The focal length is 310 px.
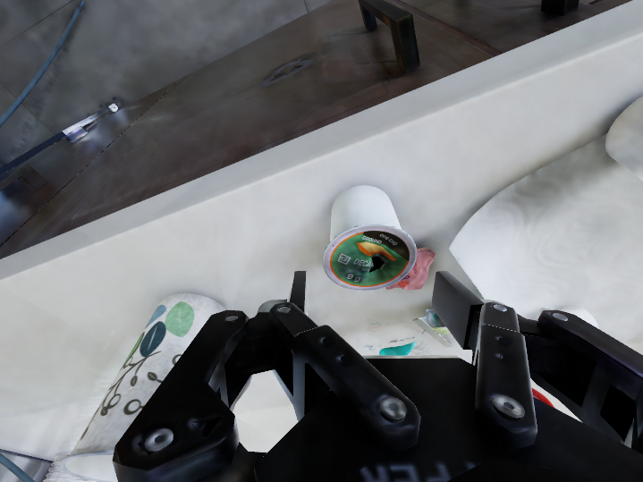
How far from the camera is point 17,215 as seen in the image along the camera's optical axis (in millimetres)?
429

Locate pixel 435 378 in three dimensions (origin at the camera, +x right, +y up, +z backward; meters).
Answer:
(0.031, -0.038, -0.084)

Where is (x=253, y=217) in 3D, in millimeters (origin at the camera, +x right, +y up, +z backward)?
(-44, 15, -199)

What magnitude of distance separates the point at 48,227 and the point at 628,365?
450 mm

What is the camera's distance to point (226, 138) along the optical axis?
0.988 ft

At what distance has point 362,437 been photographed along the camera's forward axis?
6.6 cm

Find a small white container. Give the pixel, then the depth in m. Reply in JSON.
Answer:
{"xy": [370, 250], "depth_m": 0.159}

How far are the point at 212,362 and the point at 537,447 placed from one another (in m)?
0.079

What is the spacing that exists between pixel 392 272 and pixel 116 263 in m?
0.197

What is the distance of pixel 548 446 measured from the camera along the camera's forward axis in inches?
2.53

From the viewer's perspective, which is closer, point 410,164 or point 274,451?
point 274,451

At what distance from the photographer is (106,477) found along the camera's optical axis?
203 millimetres

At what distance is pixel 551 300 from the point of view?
10.34 inches

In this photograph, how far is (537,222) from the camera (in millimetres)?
204

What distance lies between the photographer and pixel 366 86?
25.2 cm

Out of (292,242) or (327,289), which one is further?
(327,289)

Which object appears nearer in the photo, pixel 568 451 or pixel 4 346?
pixel 568 451

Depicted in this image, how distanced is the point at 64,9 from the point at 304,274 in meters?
1.126
